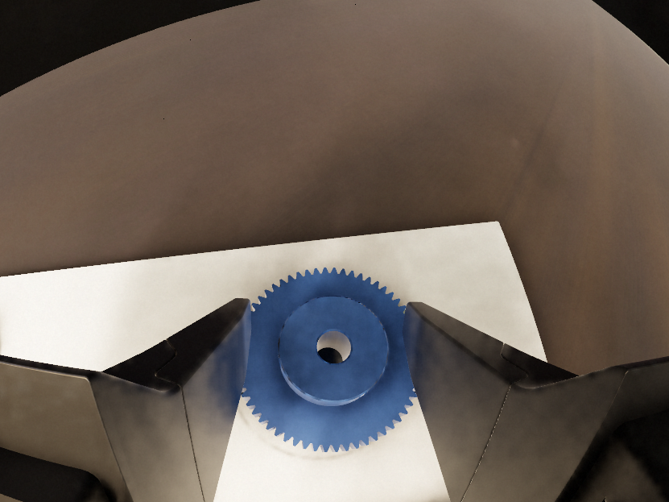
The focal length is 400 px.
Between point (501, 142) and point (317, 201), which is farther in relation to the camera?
point (501, 142)

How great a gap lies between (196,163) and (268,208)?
44 millimetres

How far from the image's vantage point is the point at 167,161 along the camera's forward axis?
0.583 feet

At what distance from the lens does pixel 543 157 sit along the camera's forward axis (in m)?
0.205

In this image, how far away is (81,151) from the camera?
177mm

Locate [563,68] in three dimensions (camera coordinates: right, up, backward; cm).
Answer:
(18.3, 14.2, -26.0)

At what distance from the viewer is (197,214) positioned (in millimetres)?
165

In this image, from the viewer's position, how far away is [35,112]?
19.0cm

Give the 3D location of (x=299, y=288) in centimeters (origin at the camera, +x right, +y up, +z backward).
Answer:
(-1.2, -1.3, -13.6)

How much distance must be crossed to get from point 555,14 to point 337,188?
33.5 cm

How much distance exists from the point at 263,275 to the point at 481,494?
10.7 centimetres

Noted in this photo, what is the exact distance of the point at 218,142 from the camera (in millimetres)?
186

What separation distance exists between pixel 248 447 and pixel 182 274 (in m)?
0.068

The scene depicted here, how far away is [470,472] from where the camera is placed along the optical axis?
69mm

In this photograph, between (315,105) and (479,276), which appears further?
(315,105)

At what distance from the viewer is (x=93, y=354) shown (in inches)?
4.95

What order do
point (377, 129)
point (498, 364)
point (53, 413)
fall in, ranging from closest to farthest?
point (53, 413) < point (498, 364) < point (377, 129)
